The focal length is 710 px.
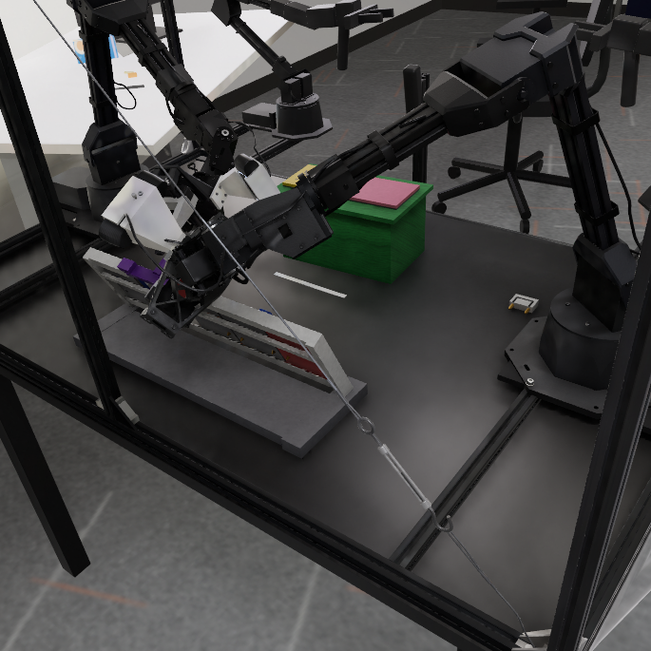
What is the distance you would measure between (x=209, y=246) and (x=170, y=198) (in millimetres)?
306

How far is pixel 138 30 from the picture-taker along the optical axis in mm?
1086

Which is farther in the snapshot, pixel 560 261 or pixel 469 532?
pixel 560 261

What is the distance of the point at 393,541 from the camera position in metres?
0.746

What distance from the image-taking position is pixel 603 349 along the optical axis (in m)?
0.852

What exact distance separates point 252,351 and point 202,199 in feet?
0.728

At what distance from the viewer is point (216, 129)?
1.045 m

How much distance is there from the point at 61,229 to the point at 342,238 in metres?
0.521

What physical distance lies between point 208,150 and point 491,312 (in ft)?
1.592

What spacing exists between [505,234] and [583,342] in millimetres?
457

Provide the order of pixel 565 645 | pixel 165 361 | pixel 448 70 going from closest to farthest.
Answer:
pixel 565 645 < pixel 448 70 < pixel 165 361

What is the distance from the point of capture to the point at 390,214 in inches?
43.39

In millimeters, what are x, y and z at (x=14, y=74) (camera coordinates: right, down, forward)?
(-291, -234, 667)

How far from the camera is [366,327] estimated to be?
107.5 centimetres

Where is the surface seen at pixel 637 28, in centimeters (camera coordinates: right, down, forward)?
(48.4, -46.1, 118.0)

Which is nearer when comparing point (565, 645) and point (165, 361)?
point (565, 645)

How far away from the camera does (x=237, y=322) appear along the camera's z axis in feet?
3.012

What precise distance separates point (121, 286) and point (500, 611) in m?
0.719

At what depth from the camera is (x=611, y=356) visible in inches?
33.66

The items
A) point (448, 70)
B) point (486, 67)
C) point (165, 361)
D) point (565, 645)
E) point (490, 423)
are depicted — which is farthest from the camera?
point (165, 361)

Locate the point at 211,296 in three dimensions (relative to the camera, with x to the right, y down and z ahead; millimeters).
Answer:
(-128, -33, 791)

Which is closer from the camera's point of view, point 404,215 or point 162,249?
point 162,249

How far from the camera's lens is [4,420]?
132.3cm
